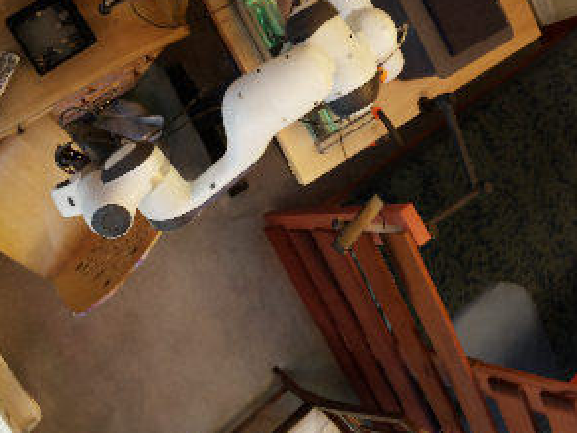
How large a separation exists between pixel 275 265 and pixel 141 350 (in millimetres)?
652

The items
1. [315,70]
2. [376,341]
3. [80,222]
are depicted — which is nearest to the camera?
[315,70]

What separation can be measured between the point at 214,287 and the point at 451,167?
1029 mm

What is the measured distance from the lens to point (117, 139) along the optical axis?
108.6cm

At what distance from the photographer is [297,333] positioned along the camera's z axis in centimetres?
252.2

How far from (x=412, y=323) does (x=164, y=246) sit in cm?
100.3

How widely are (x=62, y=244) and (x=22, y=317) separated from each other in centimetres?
52.4

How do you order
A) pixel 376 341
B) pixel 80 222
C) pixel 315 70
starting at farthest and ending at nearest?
1. pixel 376 341
2. pixel 80 222
3. pixel 315 70

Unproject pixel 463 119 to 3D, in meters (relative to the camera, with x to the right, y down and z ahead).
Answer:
(0.659, -0.358, 2.168)

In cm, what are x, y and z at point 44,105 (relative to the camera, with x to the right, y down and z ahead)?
(-60.1, -27.2, 137.7)

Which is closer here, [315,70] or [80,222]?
[315,70]

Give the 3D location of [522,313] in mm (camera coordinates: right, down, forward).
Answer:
(884, 367, 2132)

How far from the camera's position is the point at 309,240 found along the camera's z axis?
2.122 metres

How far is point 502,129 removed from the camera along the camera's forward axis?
223.7 cm

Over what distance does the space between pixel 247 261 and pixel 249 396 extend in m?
0.567

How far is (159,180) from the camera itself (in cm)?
100.1

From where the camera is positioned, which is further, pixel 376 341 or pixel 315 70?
pixel 376 341

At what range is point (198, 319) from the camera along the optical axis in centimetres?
233.9

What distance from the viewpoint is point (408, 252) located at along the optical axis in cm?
159.5

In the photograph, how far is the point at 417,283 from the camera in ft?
5.383

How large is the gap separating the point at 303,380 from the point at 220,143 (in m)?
1.070

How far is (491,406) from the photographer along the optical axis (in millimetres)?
2079
